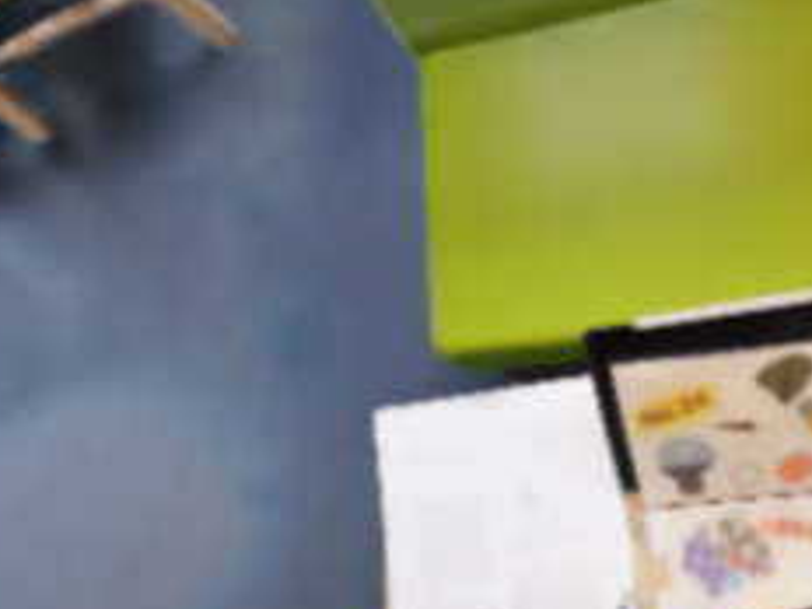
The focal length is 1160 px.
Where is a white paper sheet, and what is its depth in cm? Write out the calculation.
Pixel: (488, 498)
Edge pixels: (392, 593), (632, 553)
Size in the image = √((632 − 392)² + (593 − 553)²) = 243 px
Real size ≈ 20.8 cm
Distance from the camera = focal length × real size / size in the image = 1160 × 20.8 / 243 = 99.3 cm
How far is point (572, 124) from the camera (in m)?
1.378
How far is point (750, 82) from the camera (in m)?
1.323
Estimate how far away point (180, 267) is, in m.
2.012
